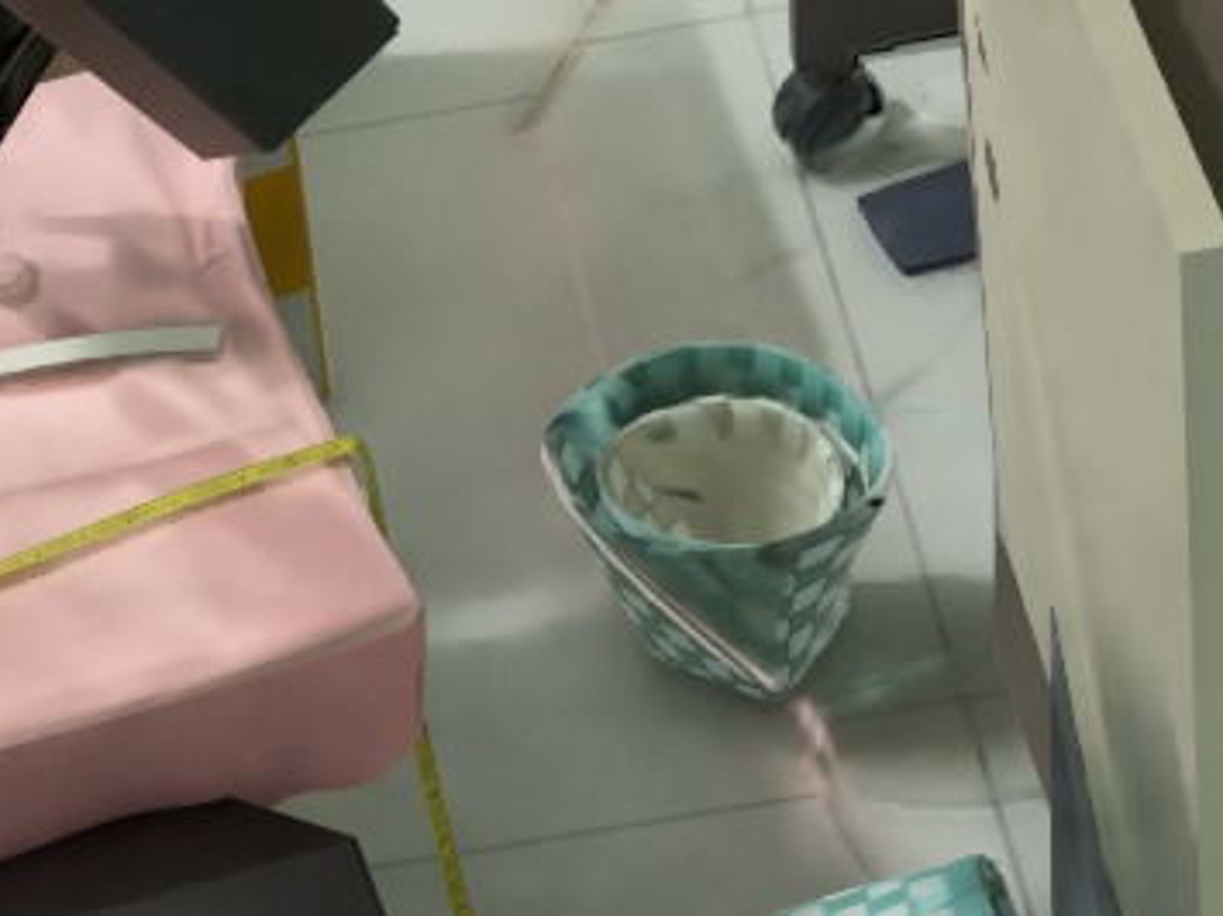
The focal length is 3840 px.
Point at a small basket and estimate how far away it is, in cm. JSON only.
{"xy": [763, 638], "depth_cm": 181.3}
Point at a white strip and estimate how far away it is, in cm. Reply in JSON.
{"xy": [63, 352], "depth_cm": 164.3}
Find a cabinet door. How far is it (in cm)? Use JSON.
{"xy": [1142, 425], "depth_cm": 124.5}
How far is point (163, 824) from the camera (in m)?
1.522
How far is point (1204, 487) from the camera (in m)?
1.175
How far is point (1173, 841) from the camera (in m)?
1.355
